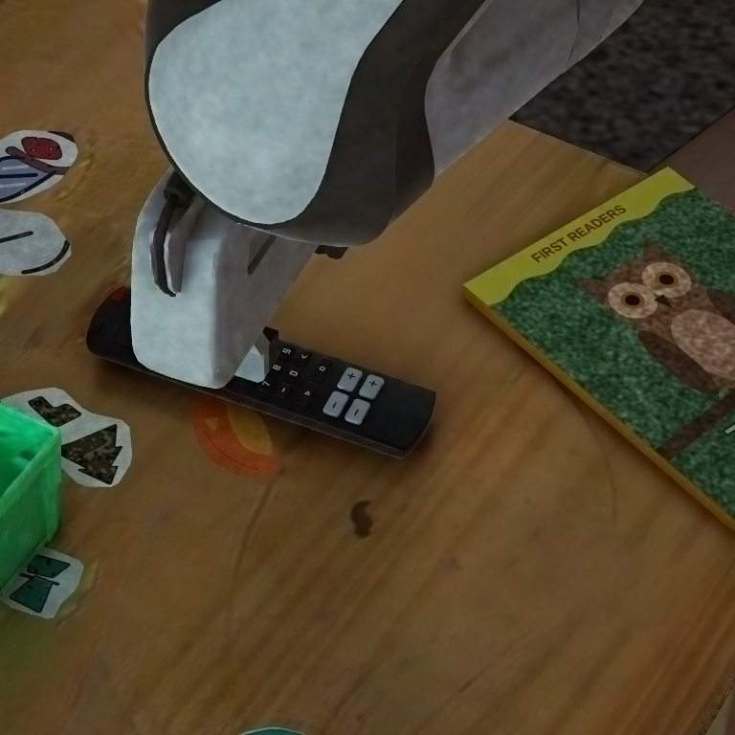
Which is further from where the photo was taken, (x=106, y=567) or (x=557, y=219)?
(x=557, y=219)

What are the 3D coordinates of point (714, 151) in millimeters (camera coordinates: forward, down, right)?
(2460, -248, 398)

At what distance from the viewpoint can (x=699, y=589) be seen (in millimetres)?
860

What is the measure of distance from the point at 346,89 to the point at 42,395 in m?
0.380

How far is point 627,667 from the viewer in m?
0.835

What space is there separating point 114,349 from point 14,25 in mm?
252

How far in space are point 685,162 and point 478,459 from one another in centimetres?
159.9

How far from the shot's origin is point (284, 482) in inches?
35.26

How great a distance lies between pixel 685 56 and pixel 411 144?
79.36 inches

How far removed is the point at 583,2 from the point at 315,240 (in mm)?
110

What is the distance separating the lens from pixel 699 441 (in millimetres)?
904

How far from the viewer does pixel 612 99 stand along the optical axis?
2507mm

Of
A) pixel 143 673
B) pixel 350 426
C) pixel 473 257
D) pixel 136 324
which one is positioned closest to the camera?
pixel 136 324

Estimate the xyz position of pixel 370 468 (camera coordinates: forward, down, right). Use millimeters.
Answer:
(901, 42, 1)

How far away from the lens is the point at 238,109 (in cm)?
60.0

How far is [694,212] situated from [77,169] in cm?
29.3

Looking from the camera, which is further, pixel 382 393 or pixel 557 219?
pixel 557 219

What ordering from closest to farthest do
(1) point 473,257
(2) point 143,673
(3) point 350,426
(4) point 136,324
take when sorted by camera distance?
(4) point 136,324
(2) point 143,673
(3) point 350,426
(1) point 473,257

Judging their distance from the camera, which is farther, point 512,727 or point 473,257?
point 473,257

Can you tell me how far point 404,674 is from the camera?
83.1cm

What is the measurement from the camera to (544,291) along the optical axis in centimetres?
96.3

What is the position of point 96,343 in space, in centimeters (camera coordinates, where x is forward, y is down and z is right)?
(92.6, -1.1, -11.7)

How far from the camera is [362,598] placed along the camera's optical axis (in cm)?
85.6
